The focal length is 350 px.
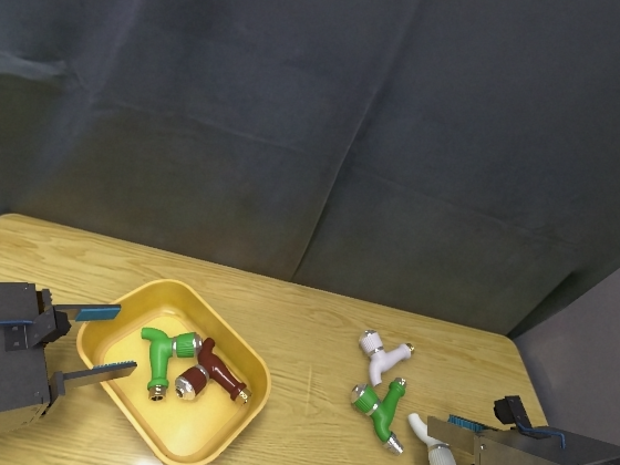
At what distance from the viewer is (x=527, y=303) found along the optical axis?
0.677 metres

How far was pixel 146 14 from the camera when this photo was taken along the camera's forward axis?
1.255ft

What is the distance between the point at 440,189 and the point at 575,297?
0.377 m

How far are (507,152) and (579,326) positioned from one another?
375 millimetres

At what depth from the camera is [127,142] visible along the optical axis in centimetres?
47.0

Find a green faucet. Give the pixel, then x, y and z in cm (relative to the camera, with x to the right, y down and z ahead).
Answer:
[368,401], at (8.5, 24.7, 51.7)

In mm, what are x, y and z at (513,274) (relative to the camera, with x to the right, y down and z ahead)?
(363, 74, 625)

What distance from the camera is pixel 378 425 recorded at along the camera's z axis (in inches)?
20.06

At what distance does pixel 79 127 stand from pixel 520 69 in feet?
1.838

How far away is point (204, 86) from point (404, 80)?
0.240m

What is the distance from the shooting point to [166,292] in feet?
1.770

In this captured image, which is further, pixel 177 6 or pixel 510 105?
pixel 510 105

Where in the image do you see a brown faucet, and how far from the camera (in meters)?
(185, 385), 0.458 meters

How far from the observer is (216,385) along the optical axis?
502 millimetres

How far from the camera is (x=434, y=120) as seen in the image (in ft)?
1.440

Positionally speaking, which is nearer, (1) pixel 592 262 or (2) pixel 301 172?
(2) pixel 301 172

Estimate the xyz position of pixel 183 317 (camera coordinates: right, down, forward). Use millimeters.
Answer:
(-200, 133, 558)

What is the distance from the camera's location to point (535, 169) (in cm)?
48.1

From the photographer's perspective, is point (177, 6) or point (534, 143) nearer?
point (177, 6)

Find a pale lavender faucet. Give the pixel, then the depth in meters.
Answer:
(380,361), 0.577 meters
